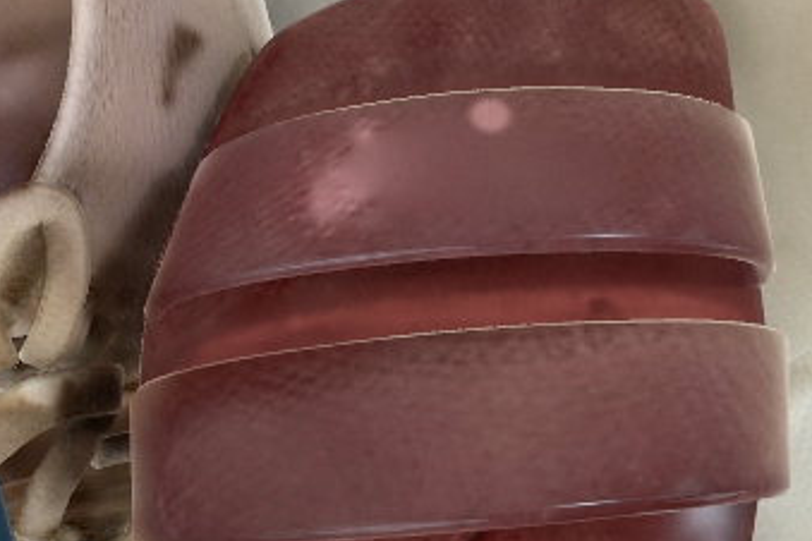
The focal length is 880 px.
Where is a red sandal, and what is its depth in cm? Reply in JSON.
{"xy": [516, 178], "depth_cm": 9.0}
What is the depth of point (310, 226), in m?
0.091
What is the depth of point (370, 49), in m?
0.119
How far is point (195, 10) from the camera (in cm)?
11.5
